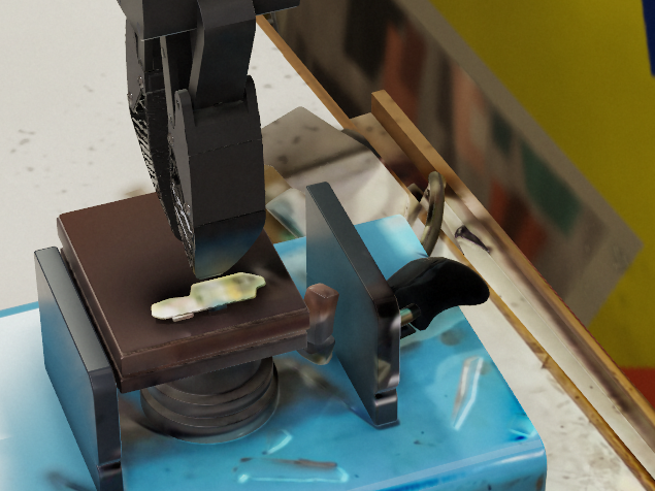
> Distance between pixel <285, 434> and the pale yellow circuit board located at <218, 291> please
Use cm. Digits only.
7.9
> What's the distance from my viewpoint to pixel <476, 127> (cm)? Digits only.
201.2
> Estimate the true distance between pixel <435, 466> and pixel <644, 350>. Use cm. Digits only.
85.3
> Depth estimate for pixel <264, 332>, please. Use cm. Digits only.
98.2
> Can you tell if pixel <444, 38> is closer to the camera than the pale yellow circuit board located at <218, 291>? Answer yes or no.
No
